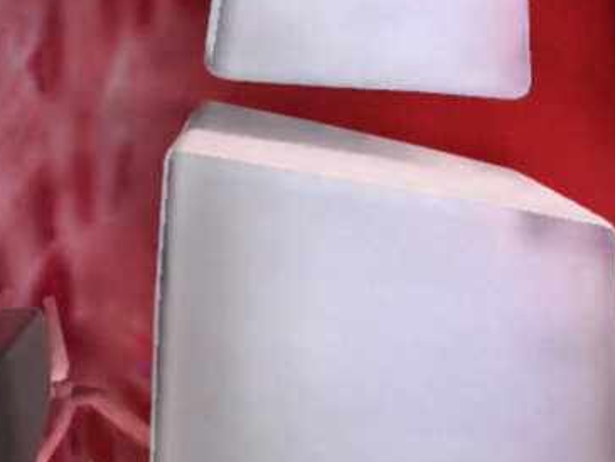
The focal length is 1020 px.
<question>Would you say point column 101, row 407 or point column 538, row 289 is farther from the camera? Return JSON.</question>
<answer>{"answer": "point column 101, row 407"}</answer>
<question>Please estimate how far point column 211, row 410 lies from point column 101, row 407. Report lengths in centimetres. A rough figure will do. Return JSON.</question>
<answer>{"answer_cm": 5}</answer>
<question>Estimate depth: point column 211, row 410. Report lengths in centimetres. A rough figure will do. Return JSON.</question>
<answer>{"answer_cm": 10}</answer>
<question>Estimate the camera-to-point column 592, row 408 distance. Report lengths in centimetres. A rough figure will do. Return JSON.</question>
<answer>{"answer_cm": 10}</answer>
